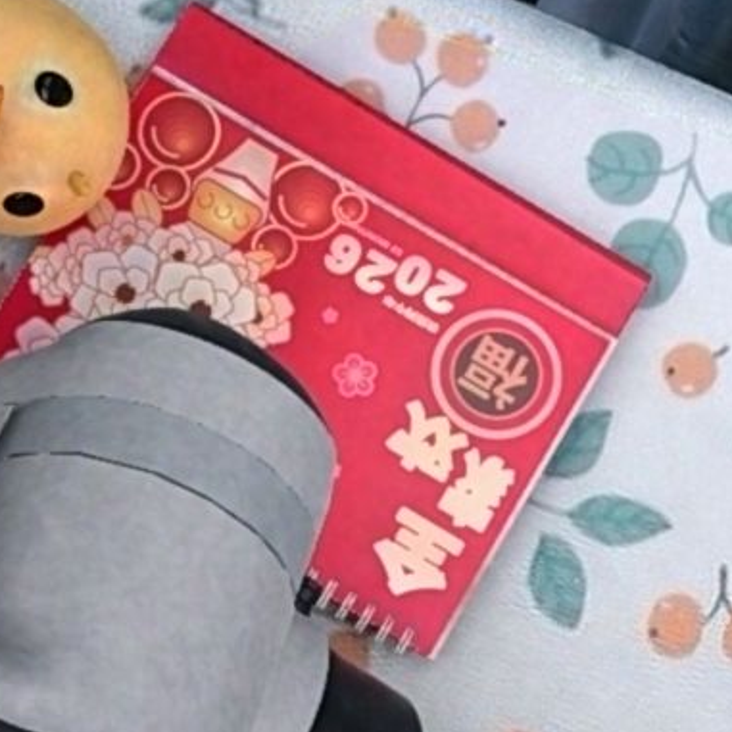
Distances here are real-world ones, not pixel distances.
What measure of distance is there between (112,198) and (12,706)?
0.346 metres

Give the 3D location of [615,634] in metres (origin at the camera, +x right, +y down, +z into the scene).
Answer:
(0.096, 0.103, 0.829)

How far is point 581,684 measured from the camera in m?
0.827

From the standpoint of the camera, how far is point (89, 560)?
0.543m

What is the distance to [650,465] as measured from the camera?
834 mm

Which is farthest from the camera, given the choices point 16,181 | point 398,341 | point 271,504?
point 398,341

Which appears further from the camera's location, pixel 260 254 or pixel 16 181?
pixel 260 254

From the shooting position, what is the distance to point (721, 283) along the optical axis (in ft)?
2.756

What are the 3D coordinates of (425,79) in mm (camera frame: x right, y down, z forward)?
(24, -113, 844)

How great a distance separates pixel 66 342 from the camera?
1.958 feet

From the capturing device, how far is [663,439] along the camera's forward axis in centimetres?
83.5

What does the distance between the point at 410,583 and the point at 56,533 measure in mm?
286

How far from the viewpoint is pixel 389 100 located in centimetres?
84.4

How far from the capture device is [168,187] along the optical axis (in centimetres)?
82.3

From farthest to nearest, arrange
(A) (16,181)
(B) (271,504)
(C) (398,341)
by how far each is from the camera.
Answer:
1. (C) (398,341)
2. (A) (16,181)
3. (B) (271,504)

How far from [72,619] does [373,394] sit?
299mm

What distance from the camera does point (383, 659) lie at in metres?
0.827

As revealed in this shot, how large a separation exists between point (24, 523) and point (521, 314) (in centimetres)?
31.3

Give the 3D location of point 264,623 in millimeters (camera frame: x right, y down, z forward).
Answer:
(-27, 68, 569)

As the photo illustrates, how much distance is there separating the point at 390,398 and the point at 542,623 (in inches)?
4.12

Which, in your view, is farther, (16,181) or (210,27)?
(210,27)

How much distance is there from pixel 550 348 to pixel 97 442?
0.968 feet
